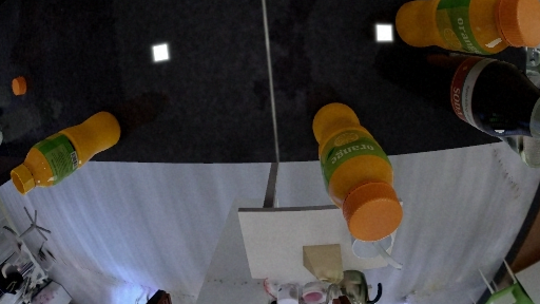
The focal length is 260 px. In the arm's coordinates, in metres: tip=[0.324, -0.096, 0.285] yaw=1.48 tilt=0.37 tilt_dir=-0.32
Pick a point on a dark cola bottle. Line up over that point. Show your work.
Dark cola bottle: at (480, 101)
Where the gripper would land: (276, 156)
Gap right in the picture ≈ 0.144 m
Gap up in the picture ≈ 0.099 m
Picture right, in the arm's axes = (cos(yaw), sin(yaw)) = (cos(1.48), sin(1.48)) = (0.091, 0.996)
Picture up, in the arm's axes = (-sin(yaw), cos(yaw)) = (-0.996, 0.091)
Move = gap right × picture right + gap up × picture up = 0.144 × (0.091, 0.996) + 0.099 × (-0.996, 0.091) = (-0.086, 0.152) m
Target = tip + move = (0.324, -0.096) + (-0.086, 0.152) = (0.238, 0.056) m
Distance to move = √((-0.086)² + 0.152²) = 0.175 m
Lined up before moving (within 0.02 m)? 0.175 ≥ 0.02, so no
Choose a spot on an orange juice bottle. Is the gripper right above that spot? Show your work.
Orange juice bottle: at (99, 136)
Where the gripper would land: (276, 156)
Gap right in the picture ≈ -0.206 m
Gap up in the picture ≈ 0.030 m
Picture right, in the arm's axes = (cos(yaw), sin(yaw)) = (cos(1.48), sin(1.48)) = (0.091, 0.996)
Picture up, in the arm's axes = (-sin(yaw), cos(yaw)) = (-0.996, 0.091)
Move = gap right × picture right + gap up × picture up = -0.206 × (0.091, 0.996) + 0.030 × (-0.996, 0.091) = (-0.049, -0.202) m
Target = tip + move = (0.324, -0.096) + (-0.049, -0.202) = (0.275, -0.298) m
Distance to move = √((-0.049)² + (-0.202)²) = 0.208 m
Lined up (within 0.02 m)? 0.208 ≥ 0.02, so no
